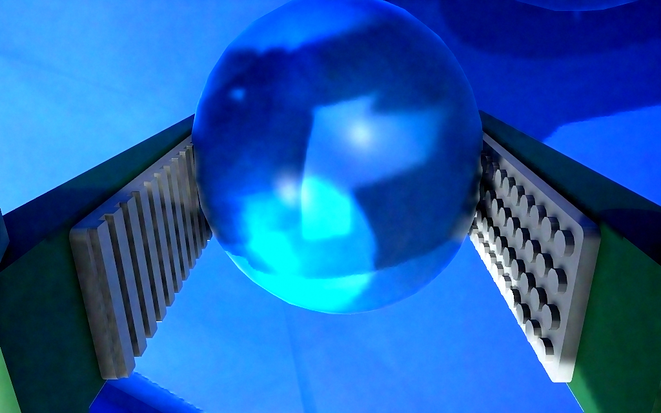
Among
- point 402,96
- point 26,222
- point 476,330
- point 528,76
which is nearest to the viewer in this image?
point 26,222

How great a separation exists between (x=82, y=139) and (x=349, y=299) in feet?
0.428

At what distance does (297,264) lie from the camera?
8.3 centimetres

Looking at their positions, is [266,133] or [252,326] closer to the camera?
[266,133]

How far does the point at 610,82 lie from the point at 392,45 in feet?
0.344

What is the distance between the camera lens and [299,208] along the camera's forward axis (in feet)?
0.253

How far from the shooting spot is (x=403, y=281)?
87mm

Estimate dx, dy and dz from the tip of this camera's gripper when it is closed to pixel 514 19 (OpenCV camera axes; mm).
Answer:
(51, -41, 17)

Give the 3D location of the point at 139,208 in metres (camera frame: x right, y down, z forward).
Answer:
(-0.027, 0.000, 0.069)

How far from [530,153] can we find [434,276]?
1.17 inches

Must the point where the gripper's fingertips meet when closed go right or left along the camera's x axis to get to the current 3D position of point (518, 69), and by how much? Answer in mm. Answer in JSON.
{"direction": "right", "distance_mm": 56}

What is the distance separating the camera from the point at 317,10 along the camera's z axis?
8.3 centimetres

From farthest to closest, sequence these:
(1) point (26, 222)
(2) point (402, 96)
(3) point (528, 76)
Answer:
(3) point (528, 76)
(2) point (402, 96)
(1) point (26, 222)

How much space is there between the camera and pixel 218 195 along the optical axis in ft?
0.279

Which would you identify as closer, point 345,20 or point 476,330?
point 345,20

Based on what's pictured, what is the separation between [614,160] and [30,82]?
198mm

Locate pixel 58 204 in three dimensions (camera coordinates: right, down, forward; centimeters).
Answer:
(-3.4, 0.0, 6.1)

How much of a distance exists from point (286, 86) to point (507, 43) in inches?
3.70

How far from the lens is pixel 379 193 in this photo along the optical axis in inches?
3.00

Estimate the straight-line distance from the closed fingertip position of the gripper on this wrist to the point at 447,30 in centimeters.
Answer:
5.4

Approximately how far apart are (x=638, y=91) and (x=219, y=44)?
0.131 metres

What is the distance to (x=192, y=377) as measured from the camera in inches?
10.74

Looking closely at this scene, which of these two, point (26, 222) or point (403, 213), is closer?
point (26, 222)

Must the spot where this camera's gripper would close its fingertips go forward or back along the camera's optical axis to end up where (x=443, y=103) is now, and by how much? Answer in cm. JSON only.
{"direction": "back", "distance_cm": 4.1}

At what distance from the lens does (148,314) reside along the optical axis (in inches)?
2.77

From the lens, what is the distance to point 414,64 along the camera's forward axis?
79 millimetres

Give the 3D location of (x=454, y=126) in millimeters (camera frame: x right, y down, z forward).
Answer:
(21, -14, 82)
